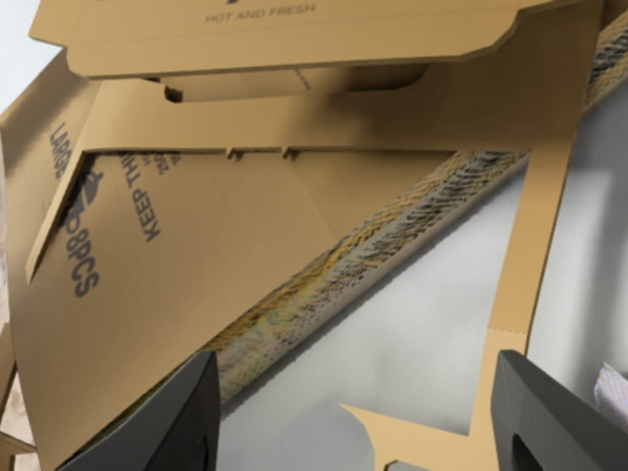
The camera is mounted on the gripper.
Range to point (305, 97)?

327 millimeters

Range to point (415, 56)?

184 millimeters

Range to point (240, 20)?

217 millimeters

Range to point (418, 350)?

289 millimeters

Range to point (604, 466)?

83 millimeters

